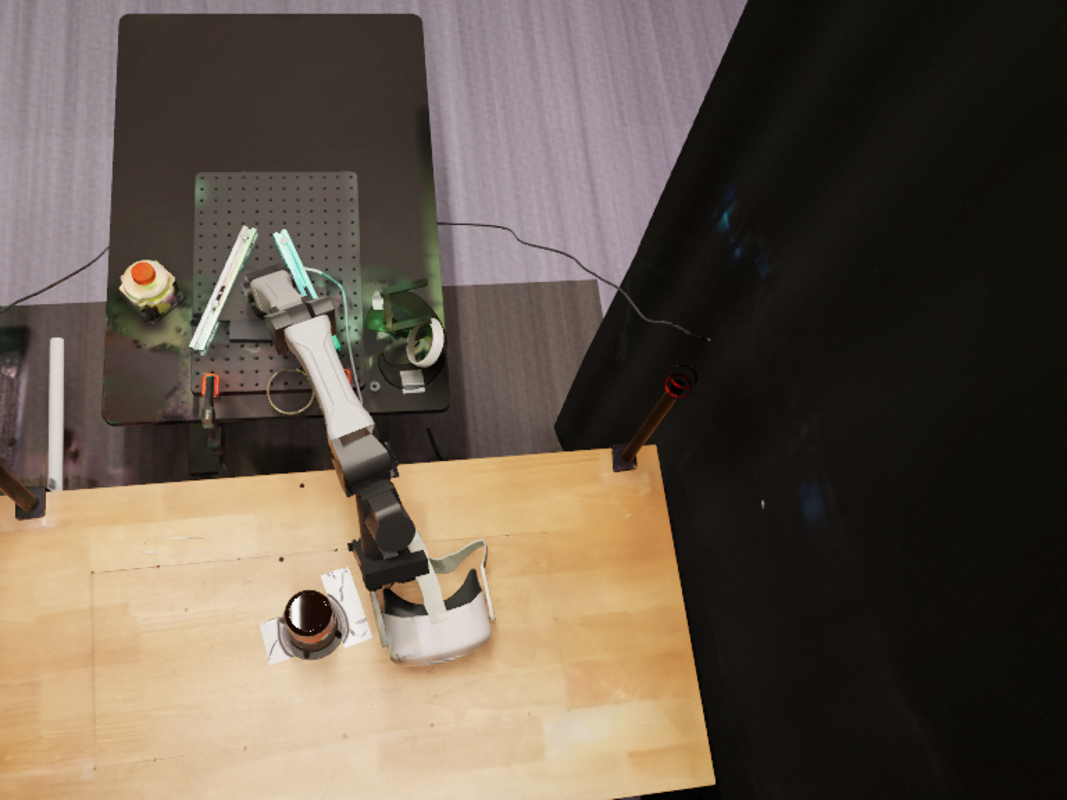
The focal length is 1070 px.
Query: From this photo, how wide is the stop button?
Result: 0.10m.
